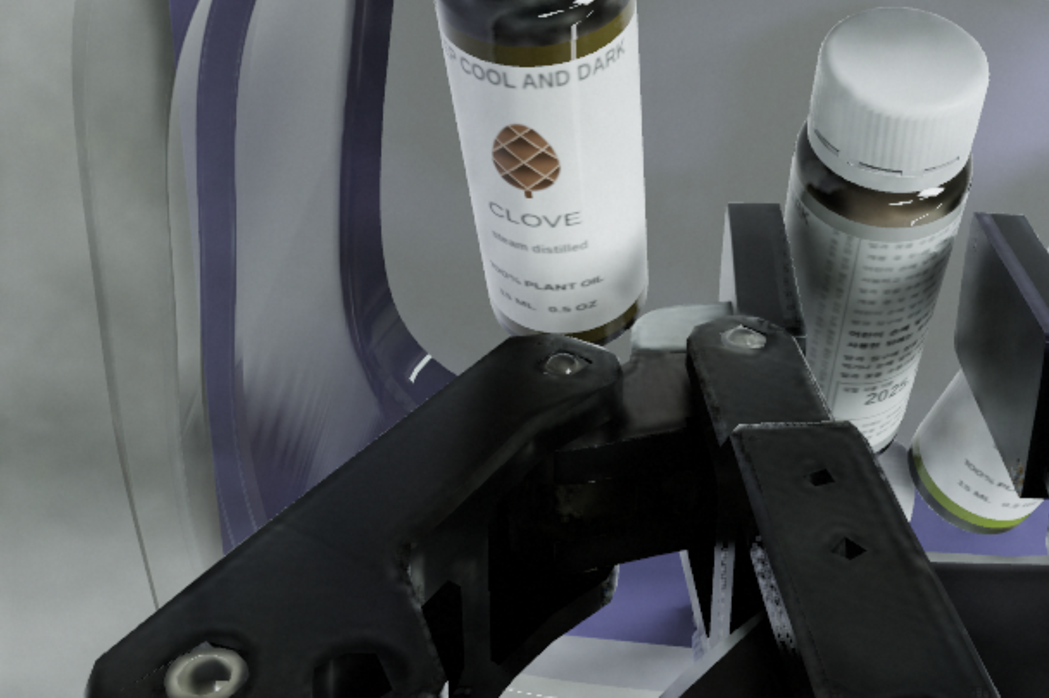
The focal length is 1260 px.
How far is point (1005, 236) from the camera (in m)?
0.163
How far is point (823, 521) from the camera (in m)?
0.095
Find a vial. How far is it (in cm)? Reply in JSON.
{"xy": [523, 99], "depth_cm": 14.6}
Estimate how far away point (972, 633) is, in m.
0.094
